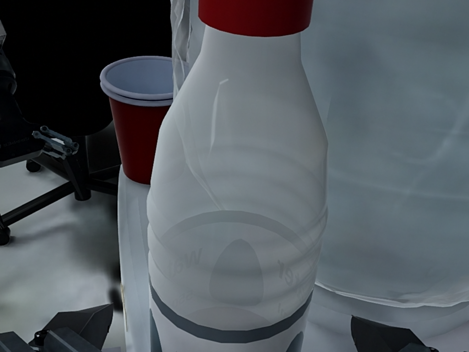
In which direction and by how much should the end effector translate sideways to align with point [316, 321], in cm? Right 5.2 cm
What is the depth gap between the gripper fingertips and point [395, 310], along the approach direction only, in cm? 8.3 cm
how should u move the fingers to reach point [383, 318] (side, height, depth)
(in cm) Right 8.8 cm, down 3.0 cm and forward 7.8 cm
